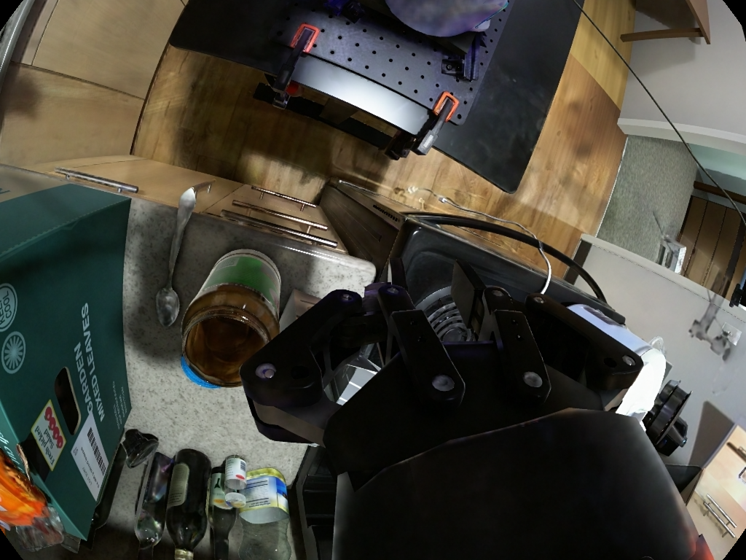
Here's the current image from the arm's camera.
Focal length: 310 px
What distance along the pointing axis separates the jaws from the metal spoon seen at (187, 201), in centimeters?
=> Something like 20.9cm.
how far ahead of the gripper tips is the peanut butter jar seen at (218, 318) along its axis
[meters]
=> The peanut butter jar seen at (218, 318): 0.132m.
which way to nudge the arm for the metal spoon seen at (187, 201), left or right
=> Left, judging by the image.
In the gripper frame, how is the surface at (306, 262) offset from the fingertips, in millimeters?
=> It's 128mm to the left, 94mm down and 247mm forward.
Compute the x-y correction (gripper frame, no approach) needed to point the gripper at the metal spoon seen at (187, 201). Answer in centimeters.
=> You'd move 28.2cm to the left and 1.2cm up.
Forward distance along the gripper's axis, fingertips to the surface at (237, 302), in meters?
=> Something like 0.078m.
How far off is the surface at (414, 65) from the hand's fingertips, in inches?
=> Something like 13.8in.
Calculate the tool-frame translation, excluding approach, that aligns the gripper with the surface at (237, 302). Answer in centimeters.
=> The alignment correction needed for the surface at (237, 302) in the gripper's frame is 15.7cm to the left and 6.5cm down.
